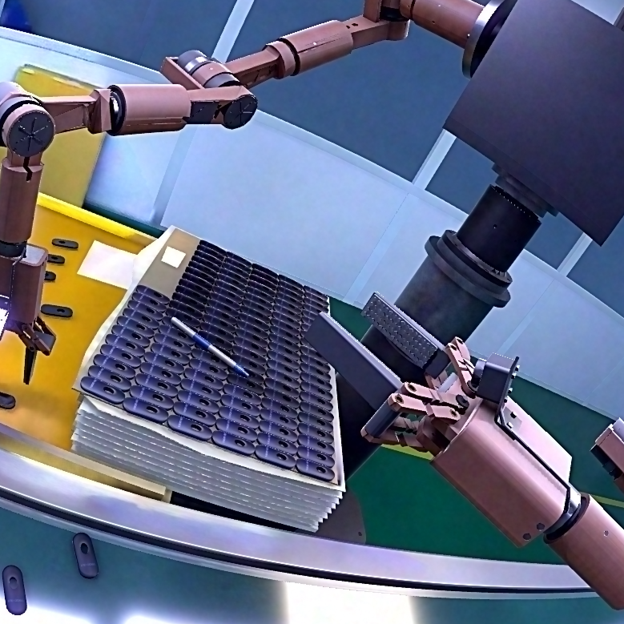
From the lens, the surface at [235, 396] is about 24.5 inches away.
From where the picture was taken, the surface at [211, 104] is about 21.7 inches away.
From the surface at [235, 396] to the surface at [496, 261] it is 16.9 inches.
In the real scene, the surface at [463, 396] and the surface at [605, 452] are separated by 14.1 inches, point to point.
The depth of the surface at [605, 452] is 19.2 inches.
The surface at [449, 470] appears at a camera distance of 10.4 inches.
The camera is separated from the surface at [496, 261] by 26.7 inches.
